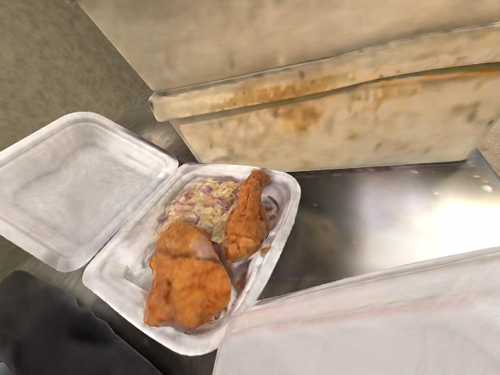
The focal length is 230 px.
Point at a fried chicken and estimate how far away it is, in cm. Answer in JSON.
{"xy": [248, 205], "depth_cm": 23.7}
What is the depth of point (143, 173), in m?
0.370
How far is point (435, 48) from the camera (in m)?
0.178
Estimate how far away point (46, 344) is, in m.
0.213
